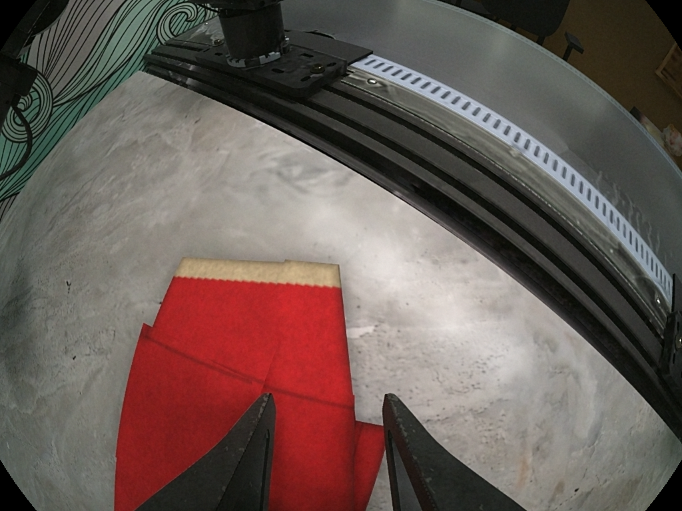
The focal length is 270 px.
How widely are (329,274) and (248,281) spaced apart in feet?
0.143

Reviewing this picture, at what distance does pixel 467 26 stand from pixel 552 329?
47.7 centimetres

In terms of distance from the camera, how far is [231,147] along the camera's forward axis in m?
0.191

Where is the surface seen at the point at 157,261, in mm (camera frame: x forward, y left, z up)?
(154, 122, -4)

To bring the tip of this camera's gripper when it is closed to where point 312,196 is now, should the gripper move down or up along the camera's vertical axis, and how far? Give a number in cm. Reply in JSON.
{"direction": "up", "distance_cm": 9.3}

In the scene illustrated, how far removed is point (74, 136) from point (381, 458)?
495mm

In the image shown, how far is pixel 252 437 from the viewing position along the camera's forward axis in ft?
0.209

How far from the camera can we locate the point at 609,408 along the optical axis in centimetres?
10.6

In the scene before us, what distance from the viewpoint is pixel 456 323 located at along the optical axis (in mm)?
138

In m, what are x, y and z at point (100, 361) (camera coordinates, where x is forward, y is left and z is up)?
(0.125, 0.164, -0.072)

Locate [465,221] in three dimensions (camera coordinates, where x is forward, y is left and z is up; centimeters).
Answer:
(18.6, -9.1, 2.5)

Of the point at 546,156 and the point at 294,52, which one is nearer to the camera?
the point at 546,156

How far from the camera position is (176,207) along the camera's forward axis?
0.170 meters

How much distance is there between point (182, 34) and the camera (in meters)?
0.324

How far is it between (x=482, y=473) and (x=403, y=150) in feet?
0.729

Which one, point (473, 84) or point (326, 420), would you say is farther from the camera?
point (473, 84)

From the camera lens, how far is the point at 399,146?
19.0cm

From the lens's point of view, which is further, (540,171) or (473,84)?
(473,84)

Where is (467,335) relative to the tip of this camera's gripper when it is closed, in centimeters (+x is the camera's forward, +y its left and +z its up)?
(4.1, -7.4, 1.2)

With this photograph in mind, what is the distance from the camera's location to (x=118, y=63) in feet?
0.926

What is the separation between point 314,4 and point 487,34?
0.302 metres

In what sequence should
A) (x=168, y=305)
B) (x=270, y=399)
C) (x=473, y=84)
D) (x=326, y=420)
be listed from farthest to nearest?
(x=473, y=84)
(x=168, y=305)
(x=326, y=420)
(x=270, y=399)

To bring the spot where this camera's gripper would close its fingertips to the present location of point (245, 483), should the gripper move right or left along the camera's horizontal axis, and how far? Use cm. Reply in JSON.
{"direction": "left", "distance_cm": 2.8}

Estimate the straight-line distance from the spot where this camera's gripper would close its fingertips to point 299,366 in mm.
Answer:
31

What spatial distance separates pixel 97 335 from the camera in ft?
0.435

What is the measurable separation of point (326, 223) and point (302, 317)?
5.9 centimetres

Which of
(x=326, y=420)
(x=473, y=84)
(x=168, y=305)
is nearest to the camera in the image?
(x=326, y=420)
